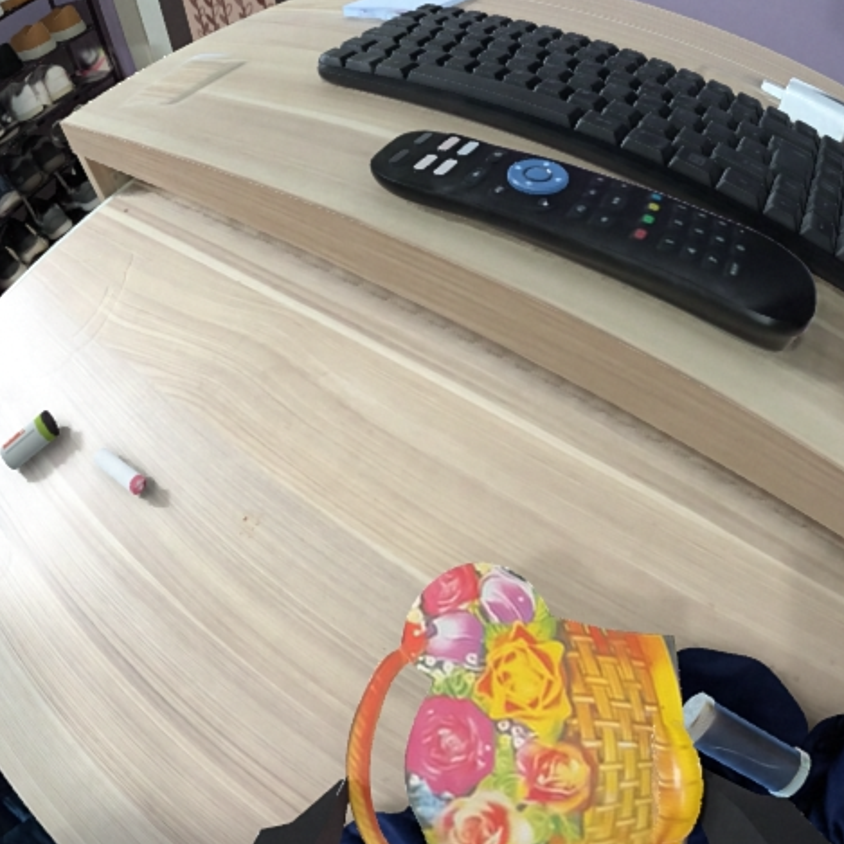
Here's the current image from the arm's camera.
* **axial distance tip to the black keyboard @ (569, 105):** 8.6 cm.
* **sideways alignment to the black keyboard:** Right: 3.8 cm.
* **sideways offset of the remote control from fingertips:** Right: 4.1 cm.
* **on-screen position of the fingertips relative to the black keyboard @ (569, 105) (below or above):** Below.
